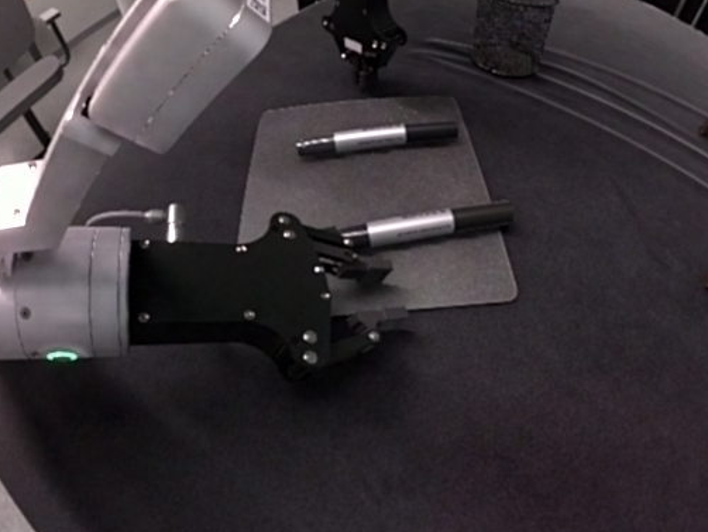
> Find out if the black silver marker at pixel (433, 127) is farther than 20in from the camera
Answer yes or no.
no
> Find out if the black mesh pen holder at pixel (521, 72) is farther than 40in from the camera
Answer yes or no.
no
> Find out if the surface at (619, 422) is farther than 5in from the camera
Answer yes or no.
yes
